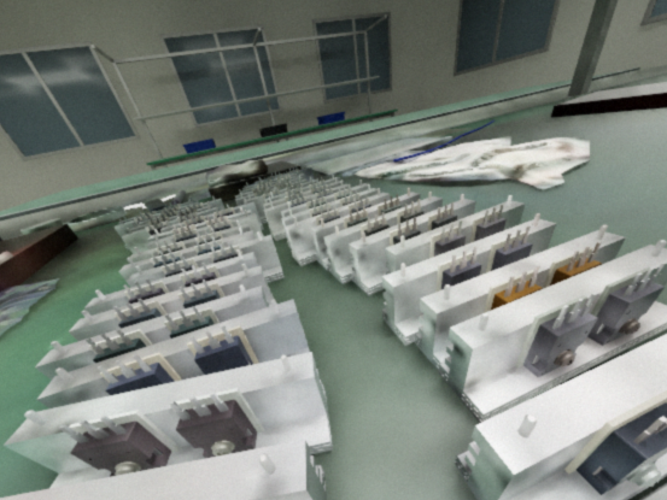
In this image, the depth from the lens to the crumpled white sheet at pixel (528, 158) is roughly 27.2 centimetres.
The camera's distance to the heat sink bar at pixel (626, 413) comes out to 4.9 centimetres.
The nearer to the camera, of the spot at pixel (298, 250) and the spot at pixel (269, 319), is the spot at pixel (269, 319).
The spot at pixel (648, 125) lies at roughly 37.1 centimetres from the camera.
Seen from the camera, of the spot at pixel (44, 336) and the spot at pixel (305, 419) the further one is the spot at pixel (44, 336).
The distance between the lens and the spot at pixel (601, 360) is 8.7 centimetres.
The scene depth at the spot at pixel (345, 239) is 14.8 centimetres.
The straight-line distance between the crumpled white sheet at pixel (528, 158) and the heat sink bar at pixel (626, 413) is 30.1 centimetres.
